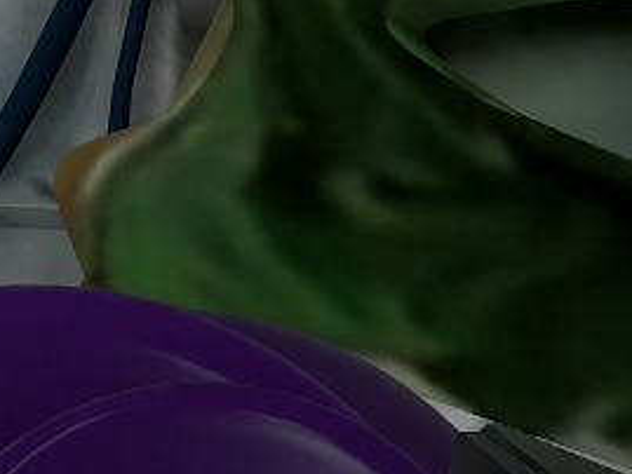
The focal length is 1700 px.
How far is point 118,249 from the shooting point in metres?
0.455

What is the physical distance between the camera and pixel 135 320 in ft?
0.371

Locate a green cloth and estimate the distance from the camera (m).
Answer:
[360,224], 0.451 m

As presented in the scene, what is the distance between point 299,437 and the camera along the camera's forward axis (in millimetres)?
79

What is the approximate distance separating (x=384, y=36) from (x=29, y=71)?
128 mm

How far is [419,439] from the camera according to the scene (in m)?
0.180

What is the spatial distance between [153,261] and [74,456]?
0.378 metres

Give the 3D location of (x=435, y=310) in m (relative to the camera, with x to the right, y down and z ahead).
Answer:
(0.031, 0.019, 0.446)

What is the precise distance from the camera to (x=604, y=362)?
444mm

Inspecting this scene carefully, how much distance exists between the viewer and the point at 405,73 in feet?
1.506

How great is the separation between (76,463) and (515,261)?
38.0cm

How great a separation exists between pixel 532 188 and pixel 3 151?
0.165 meters

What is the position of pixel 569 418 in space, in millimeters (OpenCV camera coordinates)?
(65, 47, 448)

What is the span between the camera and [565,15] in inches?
19.00

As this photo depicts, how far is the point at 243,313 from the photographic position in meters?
0.454
